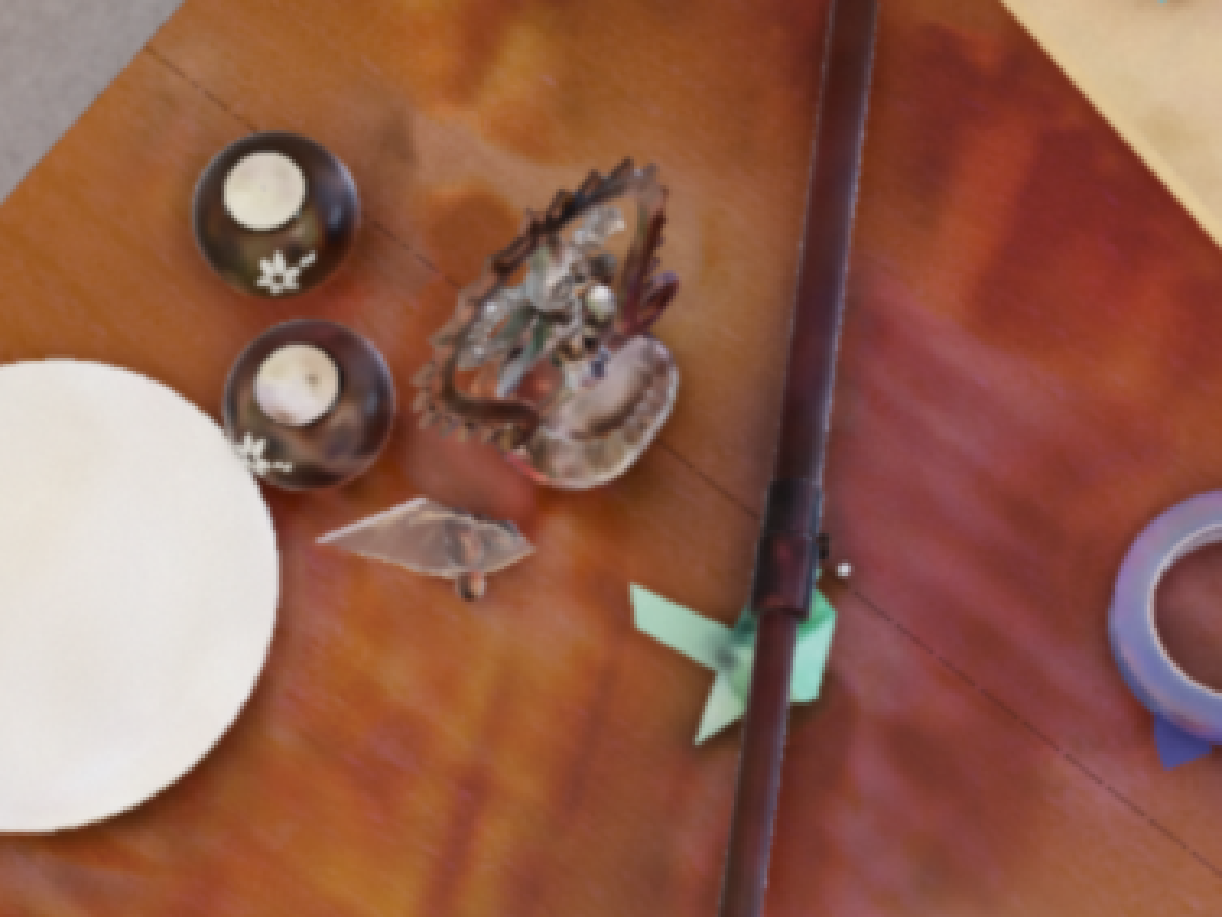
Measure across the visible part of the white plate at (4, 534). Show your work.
Real span ≈ 21.9 cm
Edges: (40, 360), (40, 832)
Span in pixels = 832 - 360 = 472 px
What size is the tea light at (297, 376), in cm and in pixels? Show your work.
Real span ≈ 4.0 cm
Edges: (297, 341), (297, 429)
Span in pixels = 429 - 341 = 88 px
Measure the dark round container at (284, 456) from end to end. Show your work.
Real span ≈ 7.7 cm
Edges: (224, 404), (396, 404)
Span in pixels = 396 - 224 = 172 px
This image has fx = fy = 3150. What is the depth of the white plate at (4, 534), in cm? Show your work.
Distance = focal length · real span / span in pixels = 3150 · 21.9 / 472 = 146.2 cm
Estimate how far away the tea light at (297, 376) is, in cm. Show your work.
Distance = focal length · real span / span in pixels = 3150 · 4.0 / 88 = 143.2 cm
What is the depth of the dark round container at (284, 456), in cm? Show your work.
Distance = focal length · real span / span in pixels = 3150 · 7.7 / 172 = 141.0 cm
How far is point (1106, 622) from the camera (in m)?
1.379
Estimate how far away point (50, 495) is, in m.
1.450
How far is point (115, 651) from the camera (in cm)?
142.6
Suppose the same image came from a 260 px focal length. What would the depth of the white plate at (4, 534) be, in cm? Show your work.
Distance = focal length · real span / span in pixels = 260 · 21.9 / 472 = 12.1 cm
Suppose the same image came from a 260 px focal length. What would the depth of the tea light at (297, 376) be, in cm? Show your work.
Distance = focal length · real span / span in pixels = 260 · 4.0 / 88 = 11.8 cm
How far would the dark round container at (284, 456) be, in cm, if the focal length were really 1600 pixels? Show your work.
Distance = focal length · real span / span in pixels = 1600 · 7.7 / 172 = 71.6 cm
